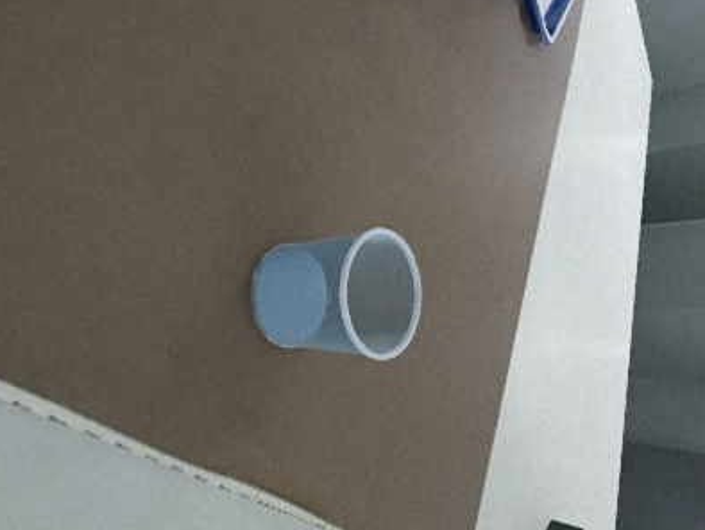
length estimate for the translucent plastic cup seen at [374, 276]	5 inches
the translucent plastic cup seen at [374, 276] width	3 inches
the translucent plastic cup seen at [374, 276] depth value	15 inches
